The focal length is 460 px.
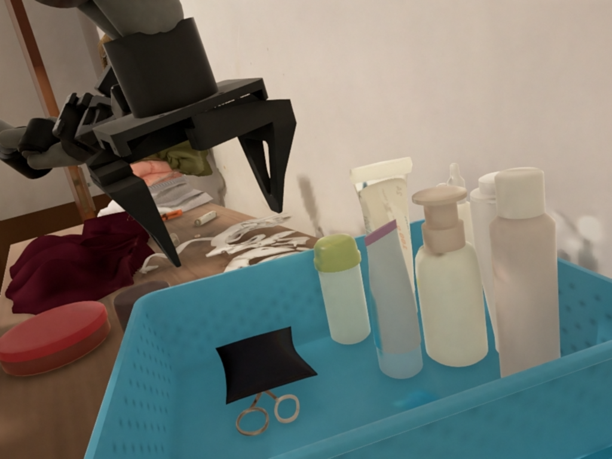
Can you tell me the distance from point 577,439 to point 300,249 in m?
0.404

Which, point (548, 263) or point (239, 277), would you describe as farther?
point (239, 277)

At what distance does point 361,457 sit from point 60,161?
24.14 inches

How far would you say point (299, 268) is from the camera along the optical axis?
40.3 centimetres

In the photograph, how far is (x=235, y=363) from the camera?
0.345 metres

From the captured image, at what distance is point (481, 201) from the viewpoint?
29.1 centimetres

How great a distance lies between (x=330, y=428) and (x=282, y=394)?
0.055 m

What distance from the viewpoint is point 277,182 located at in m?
0.331

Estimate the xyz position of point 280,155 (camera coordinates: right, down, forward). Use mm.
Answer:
(-18, -52, 318)

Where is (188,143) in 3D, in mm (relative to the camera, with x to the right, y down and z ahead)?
(-283, -208, 1097)

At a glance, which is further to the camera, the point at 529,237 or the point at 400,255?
the point at 400,255

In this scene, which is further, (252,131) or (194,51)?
(252,131)

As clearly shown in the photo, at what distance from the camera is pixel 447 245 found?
308 millimetres

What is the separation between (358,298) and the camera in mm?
375

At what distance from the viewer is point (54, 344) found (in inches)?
17.71

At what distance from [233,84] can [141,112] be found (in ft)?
0.209

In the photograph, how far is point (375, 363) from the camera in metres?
0.353
